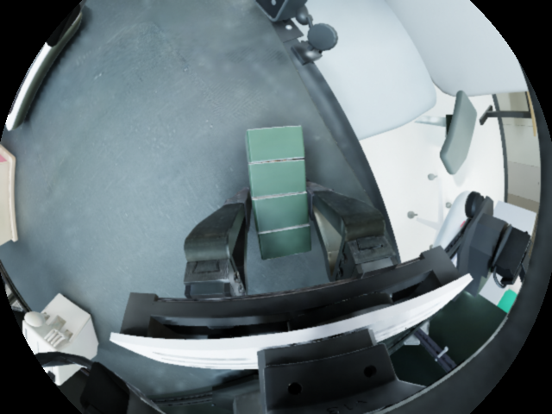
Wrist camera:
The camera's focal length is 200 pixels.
Query: I'm checking: the green sushi roll block near 274,242 further than 6 cm from the camera?
Result: yes
Query: Work out how far pixel 256,99 is from the camera's viewpoint. Use centimetres. Just the number.
Result: 15.2
Query: how far away is the green sushi slice near 271,219 from the green sushi roll block near 274,242
Use centimetres. Just the number.
Result: 1.7
Query: How far is the green sushi slice near 271,219 from where the picture was taken? Use centimetres. Just the number.
Result: 12.7
Query: Find the depth of pixel 122,212. Use centimetres. Just the number.
Result: 15.3
